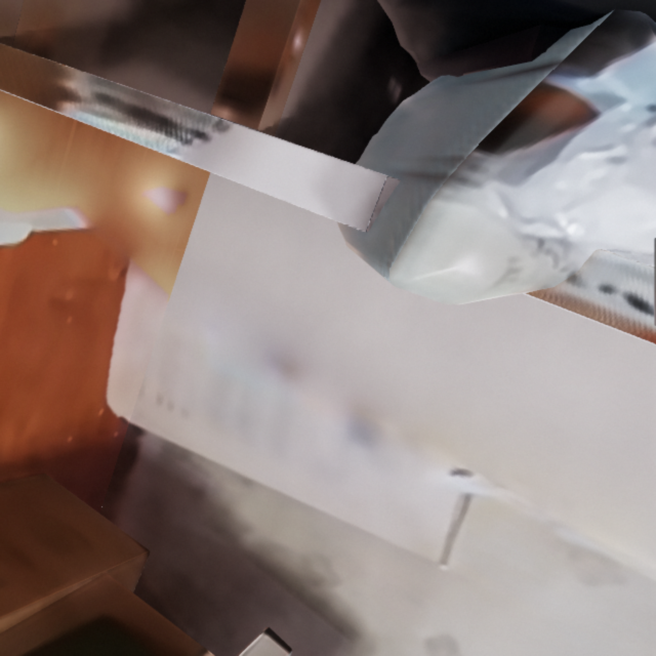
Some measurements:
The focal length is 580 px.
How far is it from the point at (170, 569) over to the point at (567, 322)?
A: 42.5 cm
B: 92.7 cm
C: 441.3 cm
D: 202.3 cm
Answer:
B
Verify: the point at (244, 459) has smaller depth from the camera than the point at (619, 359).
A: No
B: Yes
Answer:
A
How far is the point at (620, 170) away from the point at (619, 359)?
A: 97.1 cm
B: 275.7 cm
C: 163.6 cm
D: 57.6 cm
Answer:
D
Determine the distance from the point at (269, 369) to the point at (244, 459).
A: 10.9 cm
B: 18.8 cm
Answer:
B
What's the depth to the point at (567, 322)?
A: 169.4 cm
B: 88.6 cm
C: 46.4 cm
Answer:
B
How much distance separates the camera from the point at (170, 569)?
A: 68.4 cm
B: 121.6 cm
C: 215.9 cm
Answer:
B
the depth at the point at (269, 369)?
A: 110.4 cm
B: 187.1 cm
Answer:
A
